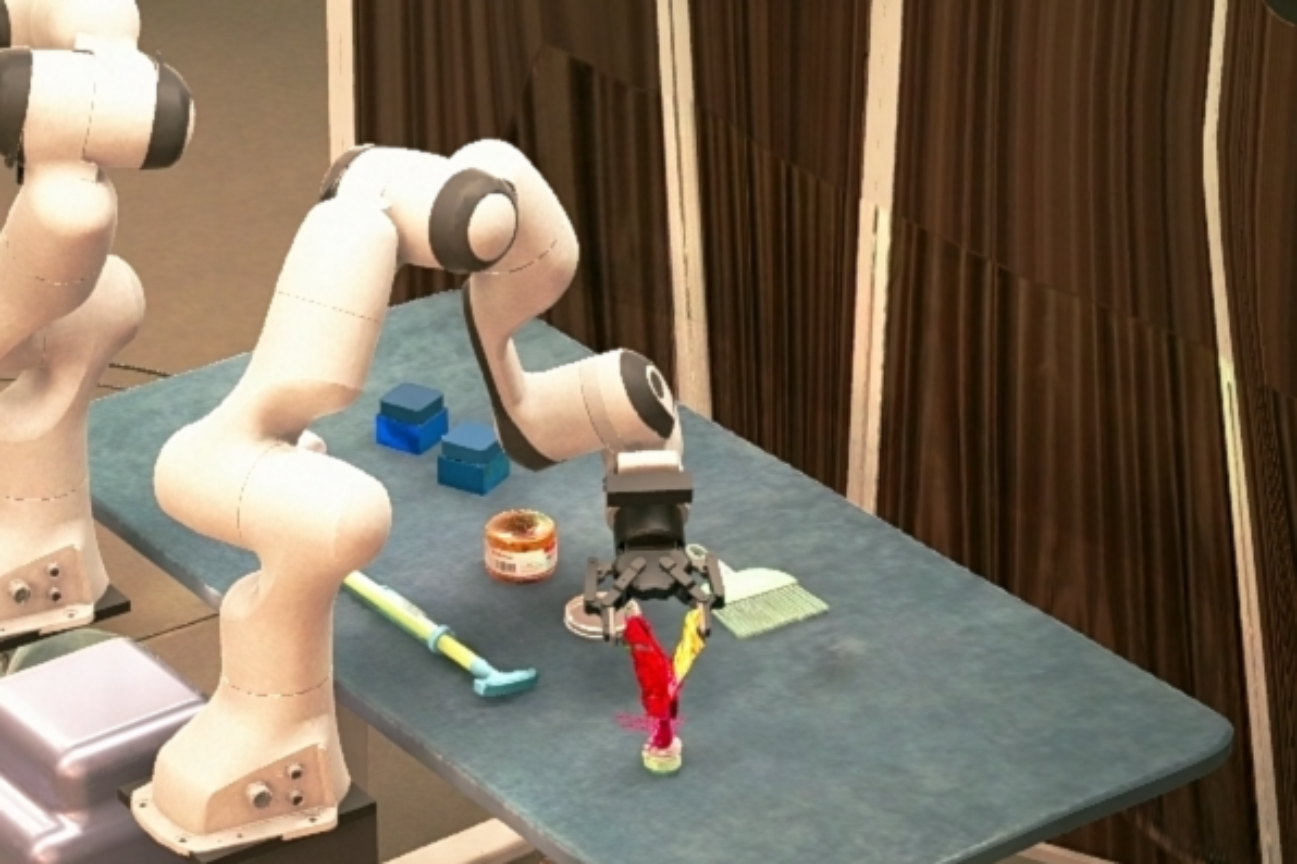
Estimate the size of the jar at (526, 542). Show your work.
Actual size ≈ 7.8 cm
Endpoints: (485, 542), (556, 542)
Apparent size = 556 - 485 = 71 px
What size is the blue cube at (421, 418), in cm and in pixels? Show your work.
Actual size ≈ 8.4 cm
Endpoints: (377, 418), (447, 418)
Apparent size = 447 - 377 = 70 px
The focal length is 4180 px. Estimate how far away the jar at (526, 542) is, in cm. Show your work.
Distance = focal length × actual size / apparent size = 4180 × 7.8 / 71 = 459.2 cm
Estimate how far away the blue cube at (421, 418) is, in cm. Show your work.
Distance = focal length × actual size / apparent size = 4180 × 8.4 / 70 = 501.6 cm
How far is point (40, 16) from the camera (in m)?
4.264
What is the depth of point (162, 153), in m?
4.197
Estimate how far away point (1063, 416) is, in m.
4.971
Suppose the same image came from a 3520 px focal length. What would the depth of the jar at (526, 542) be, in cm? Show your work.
Distance = focal length × actual size / apparent size = 3520 × 7.8 / 71 = 386.7 cm
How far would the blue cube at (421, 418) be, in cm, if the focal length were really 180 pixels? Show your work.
Distance = focal length × actual size / apparent size = 180 × 8.4 / 70 = 21.6 cm
